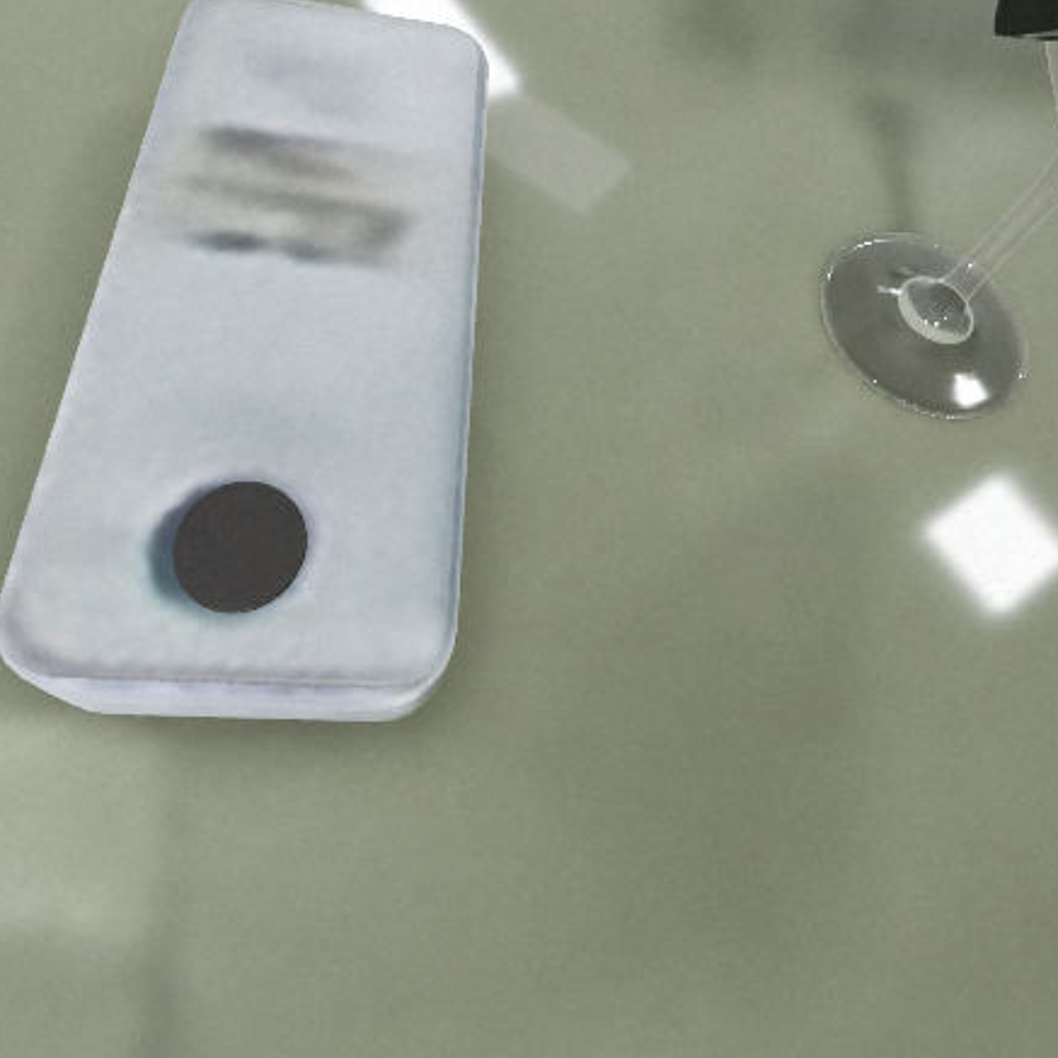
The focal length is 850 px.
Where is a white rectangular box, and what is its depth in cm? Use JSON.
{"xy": [284, 139], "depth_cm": 16.6}
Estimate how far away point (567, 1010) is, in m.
0.134
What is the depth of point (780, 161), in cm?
23.4
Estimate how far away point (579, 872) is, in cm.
14.3
